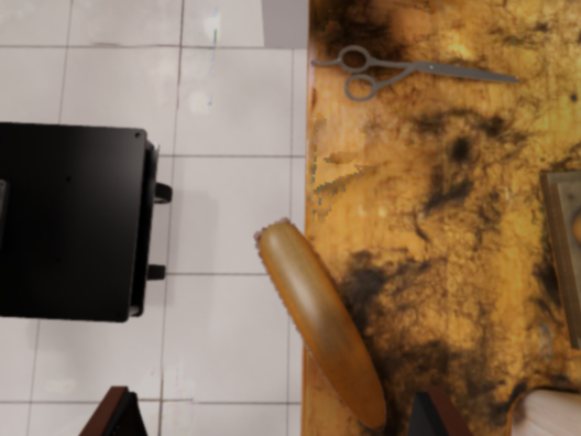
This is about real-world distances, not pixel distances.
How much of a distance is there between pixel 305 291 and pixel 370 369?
6.2cm

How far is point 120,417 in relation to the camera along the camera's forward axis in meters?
0.082

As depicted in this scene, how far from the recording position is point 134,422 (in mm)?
89

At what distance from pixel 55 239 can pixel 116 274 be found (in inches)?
6.69

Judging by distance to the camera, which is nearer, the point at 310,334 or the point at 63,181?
the point at 310,334

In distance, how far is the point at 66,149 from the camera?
0.841 metres

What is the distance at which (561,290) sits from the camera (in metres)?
0.265

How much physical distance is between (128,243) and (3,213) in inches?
12.00

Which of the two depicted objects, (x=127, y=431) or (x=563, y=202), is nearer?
(x=127, y=431)

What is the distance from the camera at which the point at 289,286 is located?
219mm

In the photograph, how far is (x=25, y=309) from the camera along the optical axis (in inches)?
30.98

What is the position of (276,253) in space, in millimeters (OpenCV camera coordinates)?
(-9, 23, 224)

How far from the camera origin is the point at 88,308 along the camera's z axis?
0.792 meters

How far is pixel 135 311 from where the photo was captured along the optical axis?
863 millimetres

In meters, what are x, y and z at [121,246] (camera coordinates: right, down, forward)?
(-0.402, 0.067, 0.814)

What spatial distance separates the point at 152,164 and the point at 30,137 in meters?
0.289
